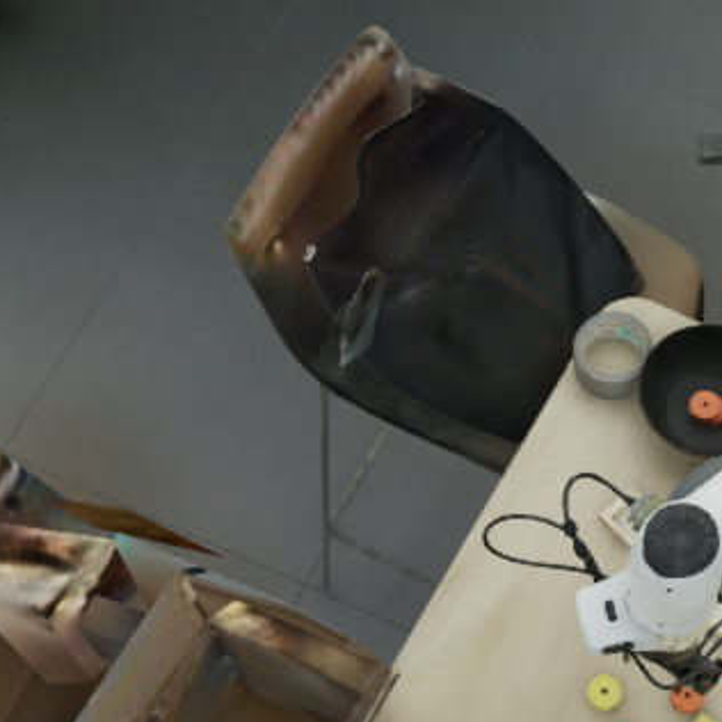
Distance of the black bowl at (x=672, y=387) from the lens in meters? Tell me briefly. Around 2.17 m.
the depth at the spot at (x=556, y=362) in meters? Tell me briefly. I'd say 2.44 m.
What is the distance between the cardboard box at (x=289, y=707) and the seat at (x=268, y=259), measured point to point in meters? Tell me briefly. I'd say 0.56 m.
Please estimate how far the black bowl at (x=672, y=387) lies from the black bag at (x=469, y=266). (Unit: meters) Tell me briefly. I get 0.35 m.
I'm wondering how far the spot at (x=556, y=362) is from the spot at (x=629, y=243). (Unit: meters) Tell me briefly. Close to 0.24 m.
